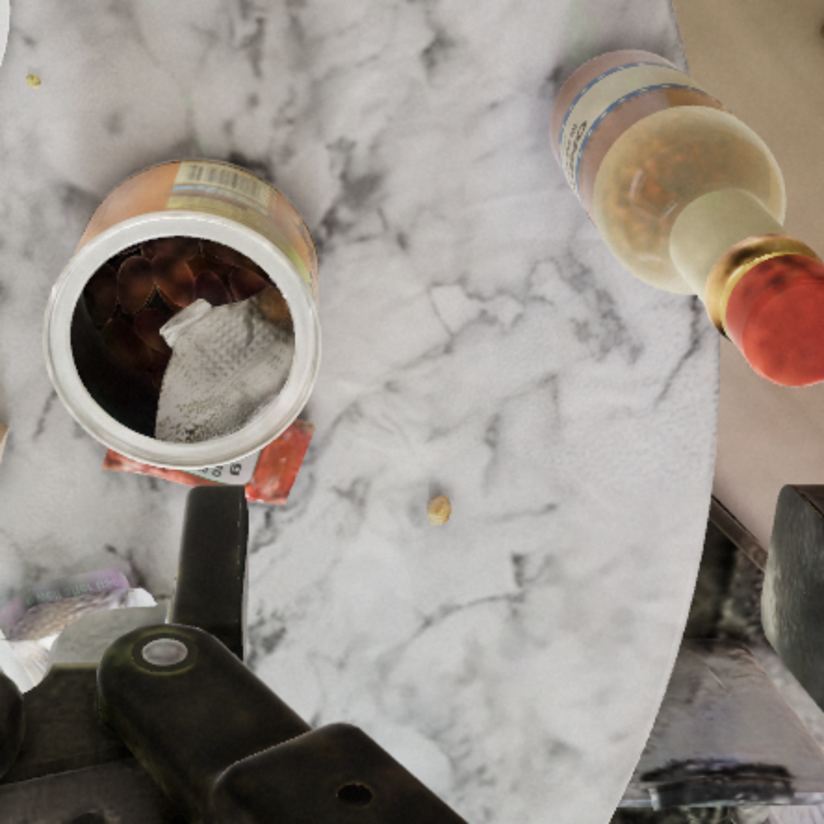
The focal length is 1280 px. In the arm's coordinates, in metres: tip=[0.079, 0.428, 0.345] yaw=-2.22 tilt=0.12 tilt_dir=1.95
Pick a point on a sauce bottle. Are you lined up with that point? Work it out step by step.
Sauce bottle: pixel (652, 147)
Going straight down, the gripper lands at: (392, 85)
Gap right in the image ≈ 0.060 m
Gap up in the image ≈ 0.007 m (measured in the arm's xy plane; from this camera angle, the point appears below the landing spot)
Image right, in the arm's axes = (cos(yaw), sin(yaw)) = (cos(-2.22), sin(-2.22)) = (-0.605, -0.797)
Image up, in the arm's axes = (-sin(yaw), cos(yaw)) = (0.797, -0.605)
Move = gap right * image right + gap up * image up = 0.060 * (-0.605, -0.797) + 0.007 * (0.797, -0.605) = (-0.031, -0.052) m
Goal = tip + move = (0.079, 0.428) + (-0.031, -0.052) = (0.048, 0.376) m
Distance to move = sqrt((-0.031)^2 + (-0.052)^2) = 0.061 m
Lined up (within 0.02 m)? 0.061 >= 0.02, so no
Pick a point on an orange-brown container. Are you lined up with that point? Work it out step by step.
Orange-brown container: pixel (179, 251)
Going straight down, the gripper lands at: (392, 85)
Gap right in the image ≈ -0.069 m
Gap up in the image ≈ -0.053 m
Image right, in the arm's axes = (cos(yaw), sin(yaw)) = (cos(-2.22), sin(-2.22)) = (-0.605, -0.797)
Image up, in the arm's axes = (-sin(yaw), cos(yaw)) = (0.797, -0.605)
Move = gap right * image right + gap up * image up = -0.069 * (-0.605, -0.797) + (-0.053) * (0.797, -0.605) = (0.000, 0.087) m
Goal = tip + move = (0.079, 0.428) + (0.000, 0.087) = (0.079, 0.515) m
Distance to move = sqrt(0.000^2 + 0.087^2) = 0.087 m
Lined up (within 0.02 m)? 0.087 >= 0.02, so no
